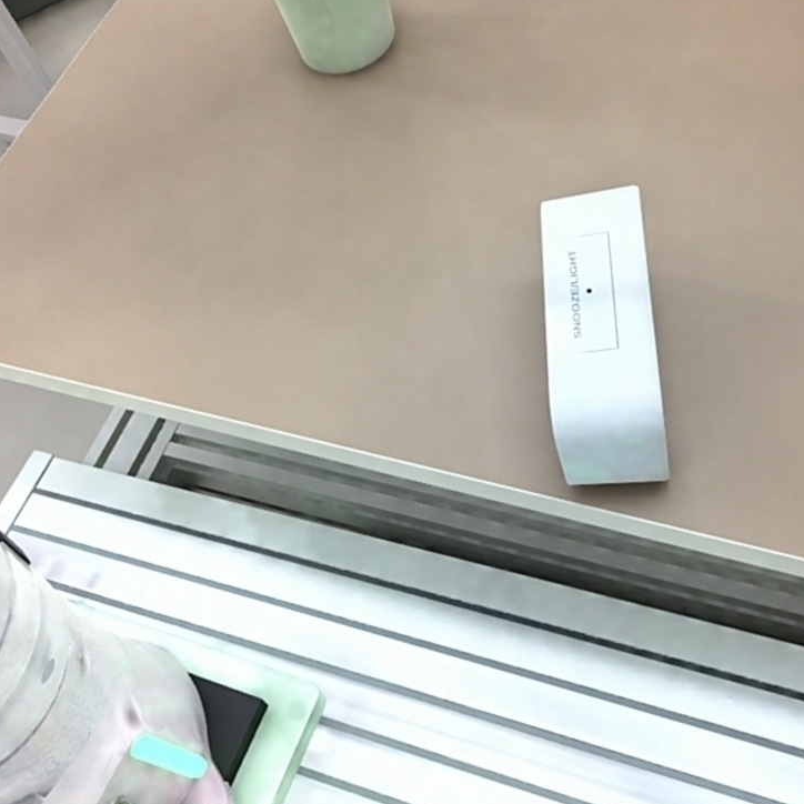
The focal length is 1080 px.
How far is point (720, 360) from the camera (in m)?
0.536
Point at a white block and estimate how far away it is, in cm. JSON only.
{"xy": [631, 430], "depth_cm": 45.9}
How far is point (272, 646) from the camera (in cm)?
66.2
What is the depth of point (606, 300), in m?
0.482
